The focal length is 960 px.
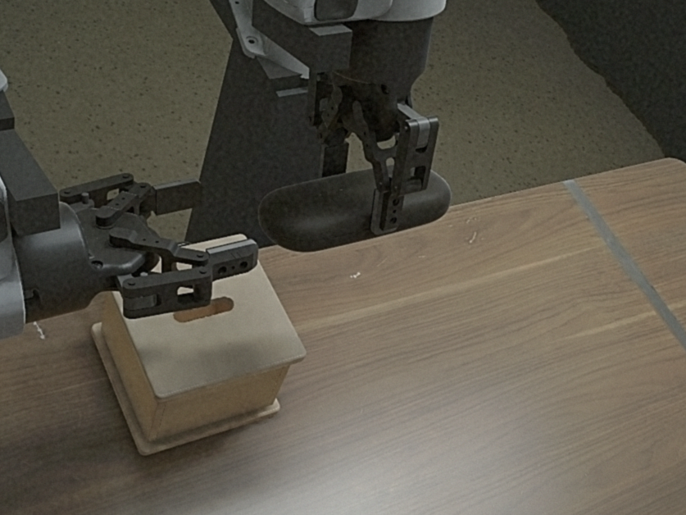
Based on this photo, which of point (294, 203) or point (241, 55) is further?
point (241, 55)

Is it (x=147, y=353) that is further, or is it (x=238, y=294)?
(x=238, y=294)

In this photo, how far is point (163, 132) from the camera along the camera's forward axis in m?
2.372

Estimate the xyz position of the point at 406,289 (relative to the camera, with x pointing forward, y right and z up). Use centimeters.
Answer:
(111.7, 7.3, -3.7)

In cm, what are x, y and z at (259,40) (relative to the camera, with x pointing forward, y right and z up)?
(127.8, -11.1, 28.8)

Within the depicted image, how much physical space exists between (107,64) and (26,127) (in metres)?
0.316

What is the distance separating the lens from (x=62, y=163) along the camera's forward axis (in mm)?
2221

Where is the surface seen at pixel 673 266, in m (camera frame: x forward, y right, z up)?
(1.268, 0.426, -0.012)

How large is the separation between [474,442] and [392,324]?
0.522 feet

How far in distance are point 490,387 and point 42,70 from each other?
1721 mm

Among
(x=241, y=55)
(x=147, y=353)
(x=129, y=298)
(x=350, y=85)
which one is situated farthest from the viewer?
(x=241, y=55)

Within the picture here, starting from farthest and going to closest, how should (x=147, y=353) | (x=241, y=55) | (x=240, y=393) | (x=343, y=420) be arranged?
(x=241, y=55) → (x=343, y=420) → (x=240, y=393) → (x=147, y=353)

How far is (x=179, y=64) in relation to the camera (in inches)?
100.02

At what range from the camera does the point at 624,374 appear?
3.707 ft

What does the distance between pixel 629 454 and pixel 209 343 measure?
19.41 inches

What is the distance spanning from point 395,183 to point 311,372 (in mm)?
371

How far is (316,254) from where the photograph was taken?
3.646 feet

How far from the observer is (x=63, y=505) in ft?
2.779

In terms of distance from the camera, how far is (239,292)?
908 millimetres

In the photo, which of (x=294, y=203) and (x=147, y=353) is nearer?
(x=294, y=203)

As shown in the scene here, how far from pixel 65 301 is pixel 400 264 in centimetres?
57.7

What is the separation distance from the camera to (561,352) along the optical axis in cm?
112.4

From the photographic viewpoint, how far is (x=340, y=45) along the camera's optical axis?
0.619m
